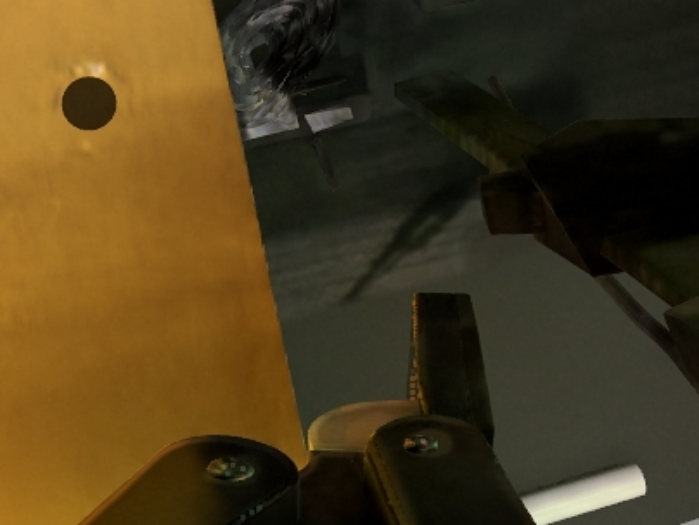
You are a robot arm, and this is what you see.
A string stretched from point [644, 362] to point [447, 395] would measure one hundred twenty-three centimetres.
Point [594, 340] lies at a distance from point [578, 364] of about three centimetres.
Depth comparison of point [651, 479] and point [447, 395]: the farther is point [651, 479].
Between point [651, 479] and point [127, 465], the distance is one hundred twenty centimetres.
